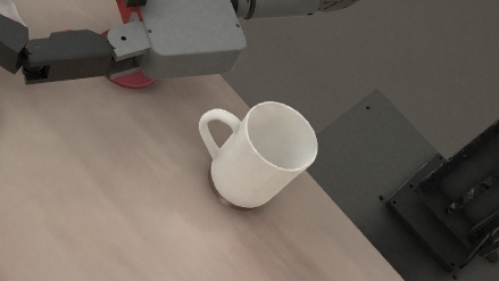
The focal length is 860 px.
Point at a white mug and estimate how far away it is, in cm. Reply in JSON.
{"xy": [269, 148], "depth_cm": 100.2}
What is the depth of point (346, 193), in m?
1.528
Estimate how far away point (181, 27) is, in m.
0.942
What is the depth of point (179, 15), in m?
0.950
